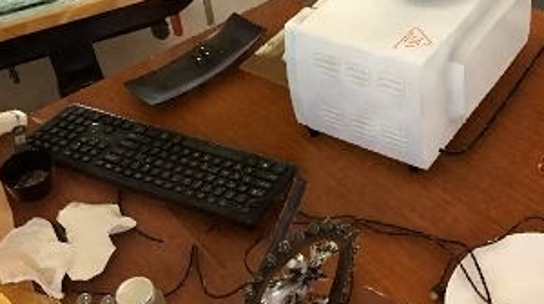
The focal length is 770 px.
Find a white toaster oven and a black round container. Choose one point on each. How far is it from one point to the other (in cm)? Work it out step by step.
White toaster oven: at (356, 44), depth ≈ 103.3 cm
Black round container: at (15, 167), depth ≈ 118.5 cm
Difference across the image ≈ 54.8 cm
Depth difference = 118.5 - 103.3 = 15.2 cm
Straight-line distance = √(difference across the image² + depth difference²) = √(54.8² + 15.2²) = 56.9 cm
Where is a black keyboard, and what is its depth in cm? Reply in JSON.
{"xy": [135, 154], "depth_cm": 118.2}
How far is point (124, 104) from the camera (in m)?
1.327
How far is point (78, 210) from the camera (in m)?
1.085
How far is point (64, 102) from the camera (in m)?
1.353
